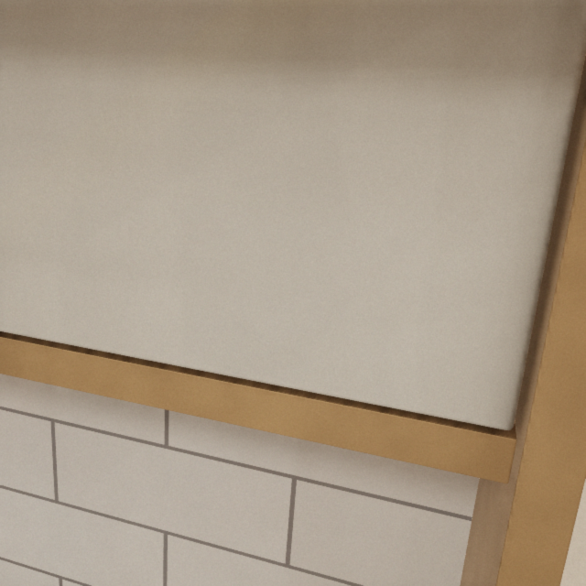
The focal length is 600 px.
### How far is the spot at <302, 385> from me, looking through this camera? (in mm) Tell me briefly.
The depth is 125 mm.

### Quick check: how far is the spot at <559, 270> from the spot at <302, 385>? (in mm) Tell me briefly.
I'd say 54 mm.

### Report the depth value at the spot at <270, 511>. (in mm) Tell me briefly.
Estimated at 214 mm.

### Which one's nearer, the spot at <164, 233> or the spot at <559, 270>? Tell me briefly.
Closer: the spot at <559, 270>

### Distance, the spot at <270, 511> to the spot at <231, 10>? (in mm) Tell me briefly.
166 mm or so.

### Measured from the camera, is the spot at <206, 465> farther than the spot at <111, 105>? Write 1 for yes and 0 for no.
1

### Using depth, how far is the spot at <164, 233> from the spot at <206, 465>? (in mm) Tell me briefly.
Somewhere around 119 mm.

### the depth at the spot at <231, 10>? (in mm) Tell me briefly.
109 mm.

